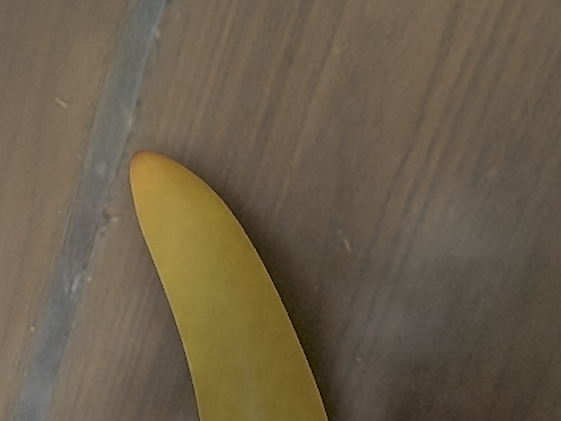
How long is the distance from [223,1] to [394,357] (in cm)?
14.5

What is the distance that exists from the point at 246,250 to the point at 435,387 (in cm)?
8.0

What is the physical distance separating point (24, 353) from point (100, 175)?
0.089 meters

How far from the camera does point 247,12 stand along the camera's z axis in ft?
0.441

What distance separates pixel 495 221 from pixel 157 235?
0.351ft

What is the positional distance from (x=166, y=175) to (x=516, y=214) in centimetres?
11.3

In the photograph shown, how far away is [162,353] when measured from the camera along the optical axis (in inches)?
4.79

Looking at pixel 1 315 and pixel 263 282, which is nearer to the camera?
pixel 263 282

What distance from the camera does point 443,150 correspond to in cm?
11.2

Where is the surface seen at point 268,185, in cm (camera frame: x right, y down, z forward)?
(-0.5, -0.7, 12.3)

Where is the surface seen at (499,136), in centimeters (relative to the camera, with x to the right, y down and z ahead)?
(7.0, -2.1, 10.9)

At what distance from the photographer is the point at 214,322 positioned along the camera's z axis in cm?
8.2

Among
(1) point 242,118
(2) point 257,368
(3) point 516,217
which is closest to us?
(2) point 257,368

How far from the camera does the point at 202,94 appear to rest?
13.4 cm

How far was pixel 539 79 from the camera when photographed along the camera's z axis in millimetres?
110

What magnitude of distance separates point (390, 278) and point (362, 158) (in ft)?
0.140

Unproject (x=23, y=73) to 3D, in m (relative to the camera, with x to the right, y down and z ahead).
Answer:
(-0.114, -0.056, 0.154)

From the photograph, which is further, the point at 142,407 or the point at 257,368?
the point at 142,407

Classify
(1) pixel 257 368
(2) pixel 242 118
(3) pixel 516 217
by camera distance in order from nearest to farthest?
(1) pixel 257 368 → (3) pixel 516 217 → (2) pixel 242 118

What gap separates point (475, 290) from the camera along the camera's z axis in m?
0.103

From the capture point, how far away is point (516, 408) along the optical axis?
94mm

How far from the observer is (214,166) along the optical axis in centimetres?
12.9
